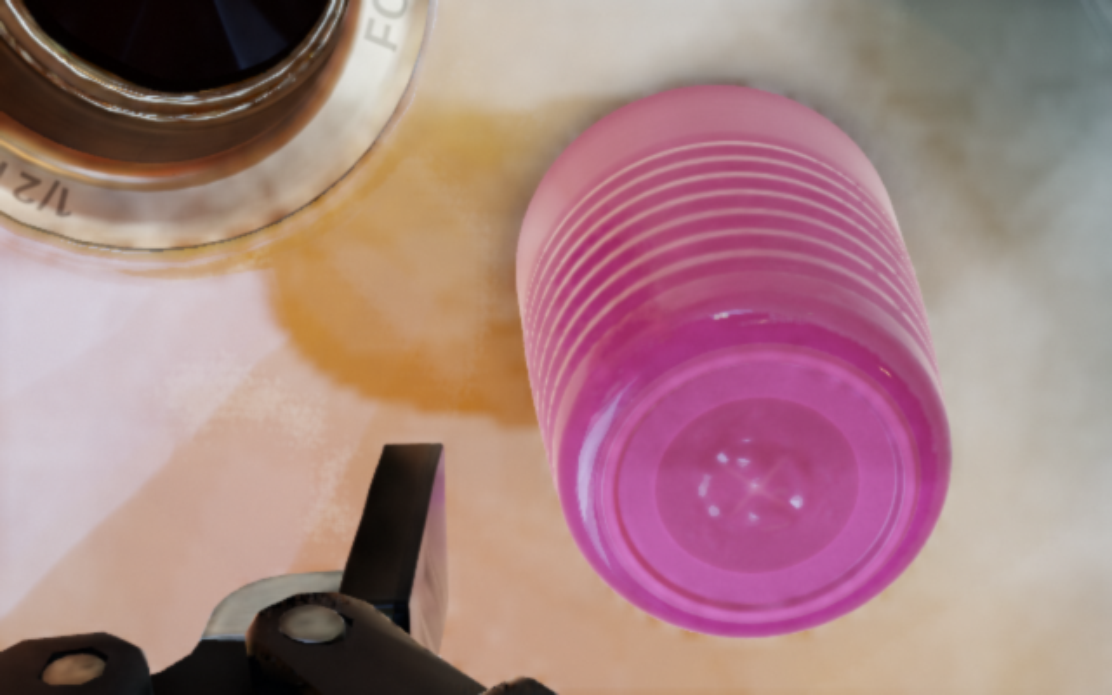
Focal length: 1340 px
- how wide the pink cup at (716, 237) is? Use centimeters.
= 6.1
- Depth reading at the pink cup at (716, 237)? Use centimeters.
= 19.6
